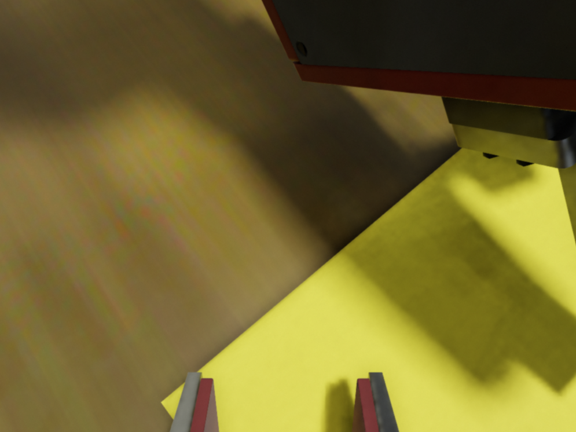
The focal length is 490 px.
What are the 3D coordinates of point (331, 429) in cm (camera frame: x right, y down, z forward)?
(1.3, 6.4, 14.6)

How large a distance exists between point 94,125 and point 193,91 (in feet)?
0.14

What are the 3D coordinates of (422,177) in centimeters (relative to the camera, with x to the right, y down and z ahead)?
(5.1, -1.5, 18.5)

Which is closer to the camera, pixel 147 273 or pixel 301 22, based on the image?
pixel 301 22

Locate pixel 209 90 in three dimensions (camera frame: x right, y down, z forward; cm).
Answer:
(-3.2, -5.2, 20.0)

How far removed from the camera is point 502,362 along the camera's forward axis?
0.15 metres

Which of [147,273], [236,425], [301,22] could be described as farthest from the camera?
[147,273]

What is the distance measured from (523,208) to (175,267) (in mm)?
126

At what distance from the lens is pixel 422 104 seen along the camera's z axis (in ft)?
0.65

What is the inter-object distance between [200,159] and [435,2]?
122 millimetres

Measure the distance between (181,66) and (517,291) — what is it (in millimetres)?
156

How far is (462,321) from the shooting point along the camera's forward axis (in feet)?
0.52

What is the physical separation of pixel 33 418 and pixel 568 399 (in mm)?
166

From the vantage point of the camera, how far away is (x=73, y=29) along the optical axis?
0.21 m

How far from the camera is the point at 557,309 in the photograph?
16.1cm

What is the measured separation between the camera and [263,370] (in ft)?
0.50

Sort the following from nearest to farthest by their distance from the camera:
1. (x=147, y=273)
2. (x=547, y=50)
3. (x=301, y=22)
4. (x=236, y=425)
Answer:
(x=547, y=50), (x=301, y=22), (x=236, y=425), (x=147, y=273)

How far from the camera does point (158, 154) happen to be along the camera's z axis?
0.620 feet

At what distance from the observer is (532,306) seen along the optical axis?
0.16m

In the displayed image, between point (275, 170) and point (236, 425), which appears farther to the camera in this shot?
point (275, 170)

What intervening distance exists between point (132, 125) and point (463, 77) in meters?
0.14

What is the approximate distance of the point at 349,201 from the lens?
18.1 centimetres

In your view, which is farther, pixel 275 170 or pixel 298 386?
pixel 275 170
